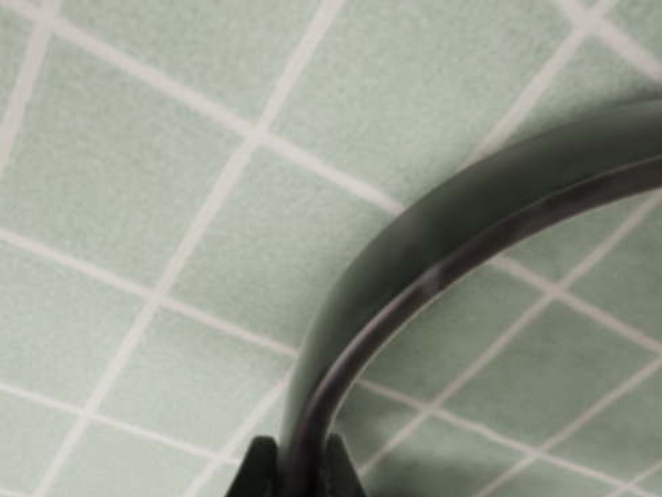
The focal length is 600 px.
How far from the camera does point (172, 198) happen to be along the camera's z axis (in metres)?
0.120

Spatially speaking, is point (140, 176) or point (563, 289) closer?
point (140, 176)

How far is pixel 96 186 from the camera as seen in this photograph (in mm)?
117

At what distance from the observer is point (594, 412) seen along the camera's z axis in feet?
0.545

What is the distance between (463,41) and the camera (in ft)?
0.342

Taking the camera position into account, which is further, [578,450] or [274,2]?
[578,450]

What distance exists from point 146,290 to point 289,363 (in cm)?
4.0

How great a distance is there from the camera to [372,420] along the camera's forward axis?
164mm

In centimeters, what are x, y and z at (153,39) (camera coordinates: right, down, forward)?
(-3.0, -3.6, 10.1)

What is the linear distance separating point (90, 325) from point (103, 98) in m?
0.058

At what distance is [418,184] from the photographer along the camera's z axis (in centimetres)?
12.1

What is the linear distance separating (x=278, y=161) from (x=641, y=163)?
0.062 metres

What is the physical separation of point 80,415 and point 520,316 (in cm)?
11.7

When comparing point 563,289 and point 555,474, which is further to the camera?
point 555,474

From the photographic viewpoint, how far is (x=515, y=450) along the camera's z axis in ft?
0.573

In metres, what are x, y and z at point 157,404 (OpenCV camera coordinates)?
(-0.046, 0.041, 0.157)

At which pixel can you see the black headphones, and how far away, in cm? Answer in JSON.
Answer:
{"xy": [535, 203], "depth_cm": 9.4}

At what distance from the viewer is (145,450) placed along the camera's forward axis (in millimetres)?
168
